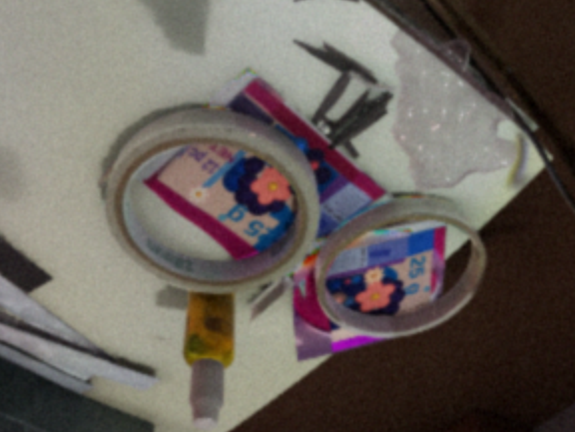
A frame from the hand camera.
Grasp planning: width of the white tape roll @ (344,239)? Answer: About 3.3 inches.
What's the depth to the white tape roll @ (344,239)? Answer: About 10.0 inches.
